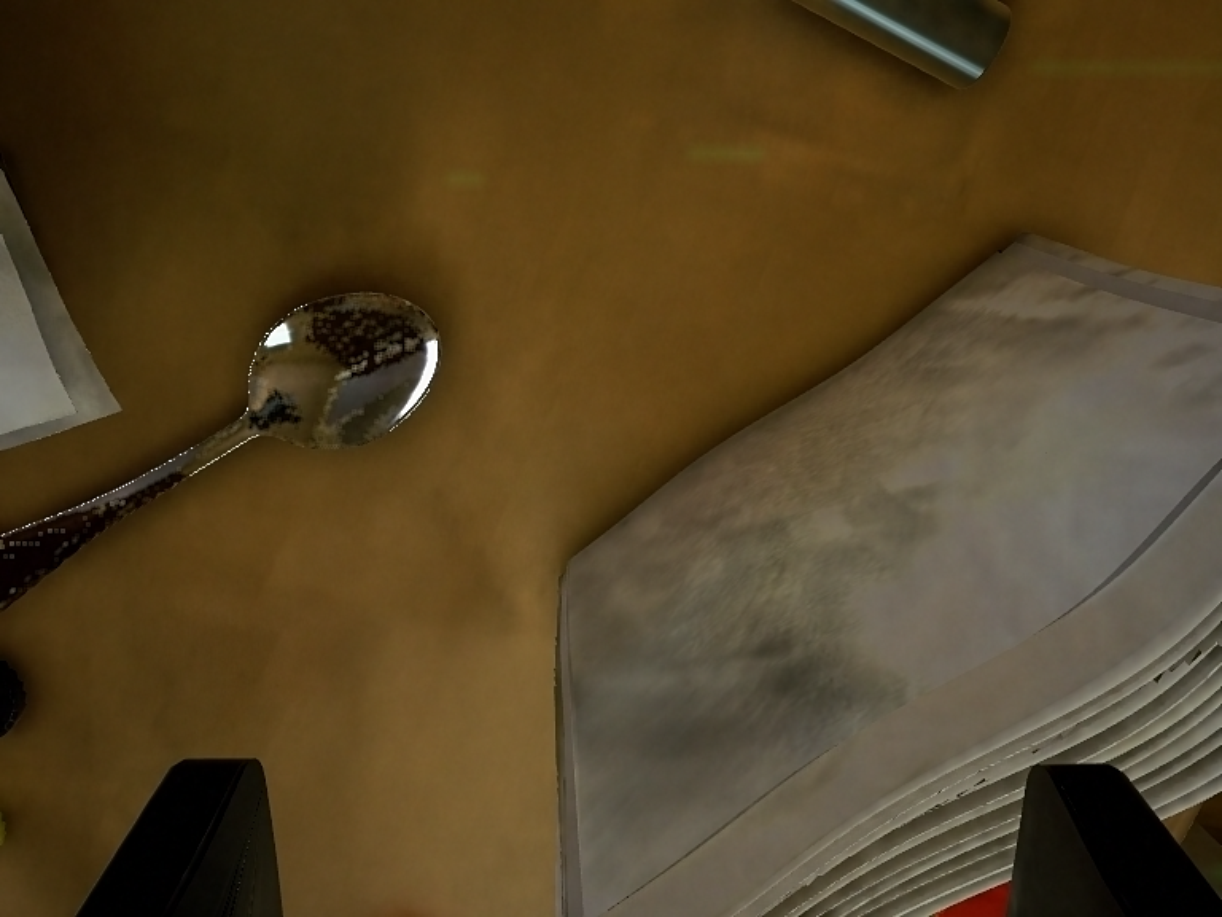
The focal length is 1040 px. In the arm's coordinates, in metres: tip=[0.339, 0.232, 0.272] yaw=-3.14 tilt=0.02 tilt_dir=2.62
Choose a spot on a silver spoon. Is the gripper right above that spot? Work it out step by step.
Silver spoon: at (315, 394)
Spot straight below the gripper: (610, 323)
Error right in the picture ≈ -0.084 m
Error up in the picture ≈ -0.020 m
Picture right, in the arm's axes = (cos(yaw), sin(yaw)) = (cos(-3.14), sin(-3.14)) = (-1.000, -0.002)
Picture up, in the arm's axes = (-sin(yaw), cos(yaw)) = (0.002, -1.000)
Move = error right × picture right + error up × picture up = -0.084 × (-1.000, -0.002) + (-0.020) × (0.002, -1.000) = (0.084, 0.020) m
Goal = tip + move = (0.339, 0.232) + (0.084, 0.020) = (0.423, 0.252) m
Distance to move = √(0.084² + 0.020²) = 0.086 m
Lined up (within 0.02 m)? 0.086 ≥ 0.02, so no
